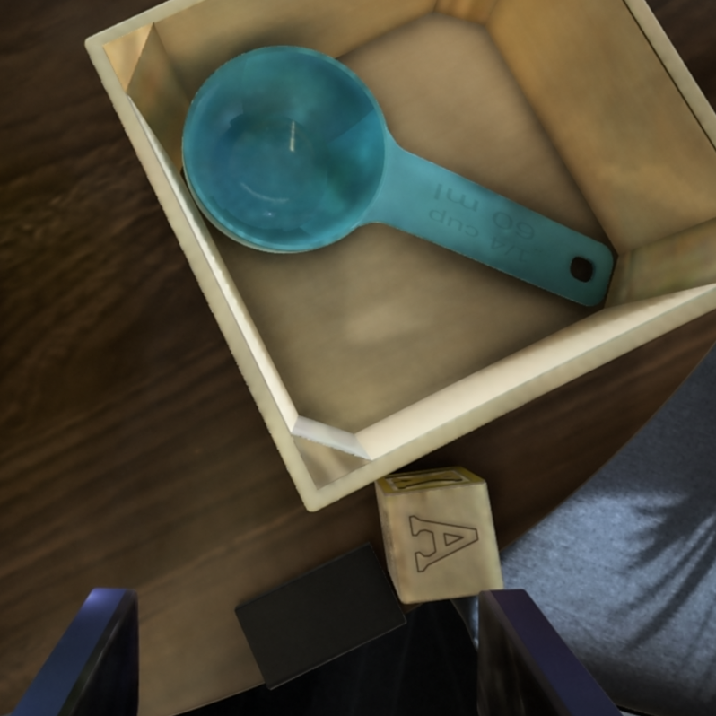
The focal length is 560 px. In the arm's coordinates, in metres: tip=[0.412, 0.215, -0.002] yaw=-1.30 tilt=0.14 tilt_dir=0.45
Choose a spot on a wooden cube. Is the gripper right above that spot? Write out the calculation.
Wooden cube: at (422, 563)
Going straight down, the gripper lands at: (311, 503)
Error right in the image ≈ 0.032 m
Error up in the image ≈ -0.010 m
Image right, in the arm's axes = (cos(yaw), sin(yaw)) = (cos(-1.30), sin(-1.30)) = (0.267, -0.964)
Image up, in the arm's axes = (-sin(yaw), cos(yaw)) = (0.964, 0.267)
Move = error right · image right + error up · image up = 0.032 · (0.267, -0.964) + (-0.010) · (0.964, 0.267) = (-0.001, -0.034) m
Goal = tip + move = (0.412, 0.215) + (-0.001, -0.034) = (0.411, 0.181) m
Length of the move = √((-0.001)² + (-0.034)²) = 0.034 m
Lined up (within 0.02 m)? 0.034 ≥ 0.02, so no
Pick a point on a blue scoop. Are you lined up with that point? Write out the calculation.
Blue scoop: at (290, 117)
Going straight down, the gripper lands at: (311, 503)
Error right in the image ≈ -0.007 m
Error up in the image ≈ 0.129 m
Image right, in the arm's axes = (cos(yaw), sin(yaw)) = (cos(-1.30), sin(-1.30)) = (0.267, -0.964)
Image up, in the arm's axes = (-sin(yaw), cos(yaw)) = (0.964, 0.267)
Move = error right · image right + error up · image up = -0.007 · (0.267, -0.964) + 0.129 · (0.964, 0.267) = (0.122, 0.041) m
Goal = tip + move = (0.412, 0.215) + (0.122, 0.041) = (0.534, 0.256) m
Length of the move = √(0.122² + 0.041²) = 0.129 m
Lined up (within 0.02 m)? 0.129 ≥ 0.02, so no
